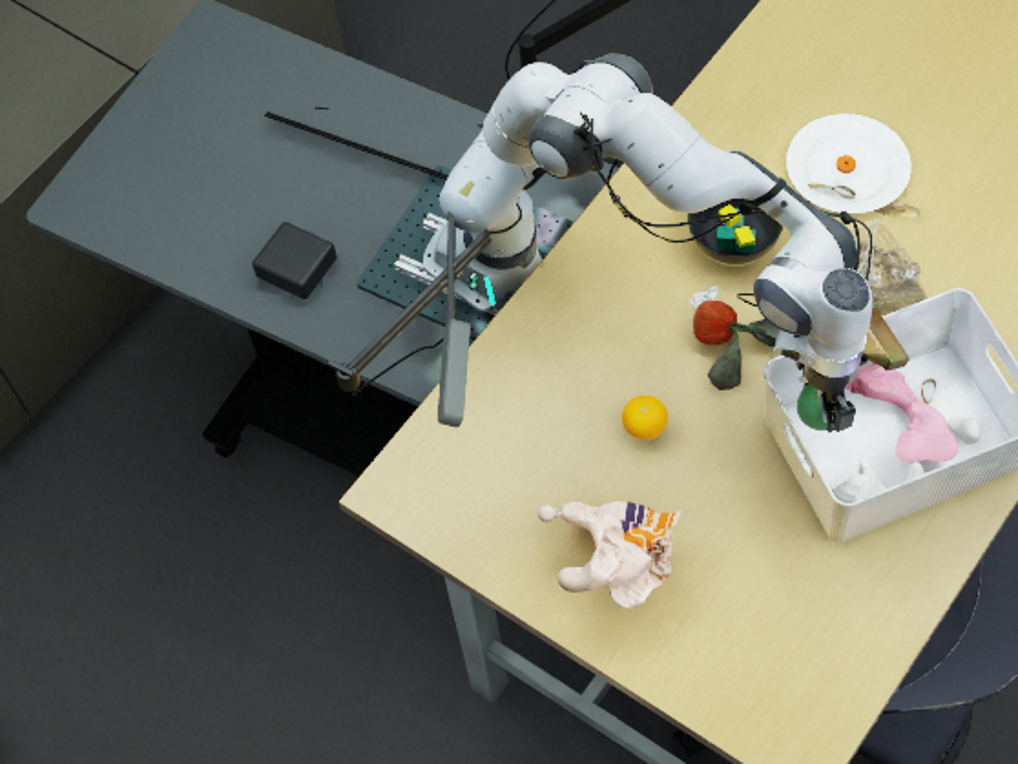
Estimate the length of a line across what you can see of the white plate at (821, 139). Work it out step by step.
Actual size ≈ 22.5 cm
Edge pixels: (786, 164), (910, 164)
Size in the image = 910 - 786 = 124 px
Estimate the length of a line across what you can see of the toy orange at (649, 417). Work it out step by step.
Actual size ≈ 7.4 cm
Edge pixels: (622, 417), (667, 417)
Size in the image = 667 - 622 = 45 px
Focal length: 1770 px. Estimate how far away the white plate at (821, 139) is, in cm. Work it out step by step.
Distance from the camera = focal length * actual size / size in the image = 1770 * 22.5 / 124 = 321.2 cm
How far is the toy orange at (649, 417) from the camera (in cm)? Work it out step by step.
Distance from the camera = focal length * actual size / size in the image = 1770 * 7.4 / 45 = 291.1 cm
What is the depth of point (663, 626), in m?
2.826
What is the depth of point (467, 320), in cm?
322.9
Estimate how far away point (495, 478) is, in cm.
296.2
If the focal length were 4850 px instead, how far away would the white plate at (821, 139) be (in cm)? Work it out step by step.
Distance from the camera = focal length * actual size / size in the image = 4850 * 22.5 / 124 = 880.0 cm
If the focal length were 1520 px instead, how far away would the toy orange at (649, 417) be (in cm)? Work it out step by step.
Distance from the camera = focal length * actual size / size in the image = 1520 * 7.4 / 45 = 250.0 cm
